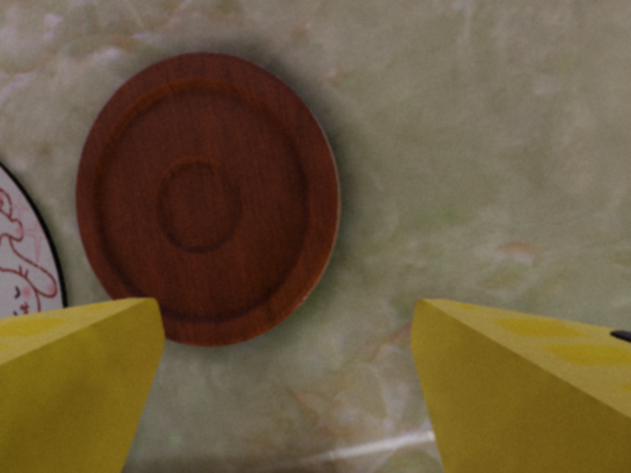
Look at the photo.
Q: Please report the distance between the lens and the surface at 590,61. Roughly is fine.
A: approx. 4 in
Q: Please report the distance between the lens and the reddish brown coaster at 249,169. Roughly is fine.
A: approx. 5 in
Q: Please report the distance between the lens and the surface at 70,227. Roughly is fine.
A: approx. 6 in
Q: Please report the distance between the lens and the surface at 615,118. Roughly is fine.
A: approx. 4 in
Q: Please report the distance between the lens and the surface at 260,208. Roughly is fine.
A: approx. 5 in
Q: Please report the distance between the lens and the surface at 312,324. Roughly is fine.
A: approx. 5 in
